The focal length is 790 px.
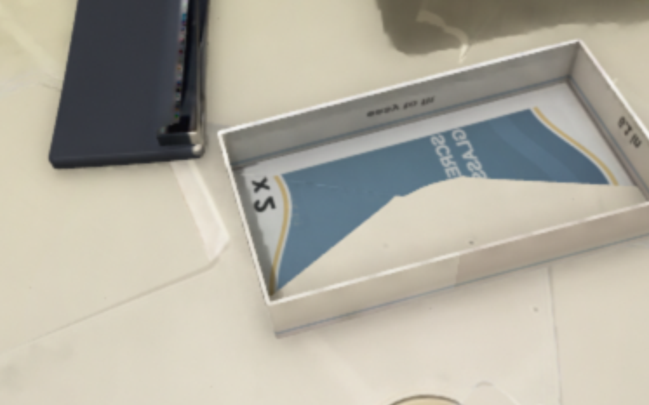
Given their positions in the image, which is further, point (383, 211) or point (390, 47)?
point (390, 47)

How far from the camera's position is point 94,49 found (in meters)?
0.40

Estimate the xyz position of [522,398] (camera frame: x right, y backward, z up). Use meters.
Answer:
(0.072, -0.294, -0.072)

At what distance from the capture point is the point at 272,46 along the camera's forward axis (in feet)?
1.33

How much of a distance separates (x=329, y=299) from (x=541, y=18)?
0.656ft

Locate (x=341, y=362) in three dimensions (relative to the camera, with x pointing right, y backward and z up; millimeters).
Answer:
(7, -305, -62)

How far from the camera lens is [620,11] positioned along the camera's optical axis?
1.325 ft

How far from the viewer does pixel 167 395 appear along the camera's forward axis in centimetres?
30.1

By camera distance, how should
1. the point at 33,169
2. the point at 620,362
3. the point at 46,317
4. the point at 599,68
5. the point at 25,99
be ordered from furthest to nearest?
the point at 25,99 → the point at 33,169 → the point at 599,68 → the point at 46,317 → the point at 620,362

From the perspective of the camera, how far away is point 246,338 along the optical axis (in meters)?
0.31

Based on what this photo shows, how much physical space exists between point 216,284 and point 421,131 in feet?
0.39

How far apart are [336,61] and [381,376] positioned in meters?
0.17

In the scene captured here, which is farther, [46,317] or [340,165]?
[340,165]

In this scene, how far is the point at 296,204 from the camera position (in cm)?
34.7

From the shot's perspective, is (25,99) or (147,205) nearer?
(147,205)

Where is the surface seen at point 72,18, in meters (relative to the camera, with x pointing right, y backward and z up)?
(-0.140, -0.428, 0.102)

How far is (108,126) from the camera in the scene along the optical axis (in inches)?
14.59

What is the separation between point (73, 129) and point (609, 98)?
24.4 centimetres

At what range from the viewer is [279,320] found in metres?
0.30

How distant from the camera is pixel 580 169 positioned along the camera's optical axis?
35.0 centimetres

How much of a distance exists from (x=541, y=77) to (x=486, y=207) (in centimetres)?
7.3

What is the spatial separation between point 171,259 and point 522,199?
0.15 meters

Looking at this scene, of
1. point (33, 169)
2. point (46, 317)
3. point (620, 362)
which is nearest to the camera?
point (620, 362)
